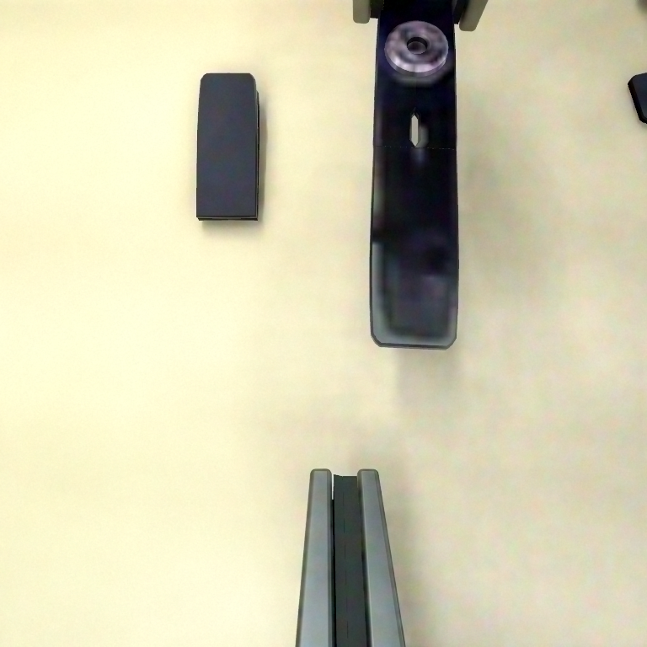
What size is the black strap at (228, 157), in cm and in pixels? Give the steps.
True span ≈ 4.8 cm
Opposite edges: (228, 72), (228, 220)
Span in pixels = 220 - 72 = 148 px
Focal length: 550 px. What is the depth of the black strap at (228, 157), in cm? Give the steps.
Depth = focal length · true span / span in pixels = 550 · 4.8 / 148 = 17.8 cm
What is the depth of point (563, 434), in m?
0.167
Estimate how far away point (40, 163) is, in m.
0.185
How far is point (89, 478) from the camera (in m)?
0.165
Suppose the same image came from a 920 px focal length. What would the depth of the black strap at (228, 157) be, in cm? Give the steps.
Depth = focal length · true span / span in pixels = 920 · 4.8 / 148 = 29.8 cm
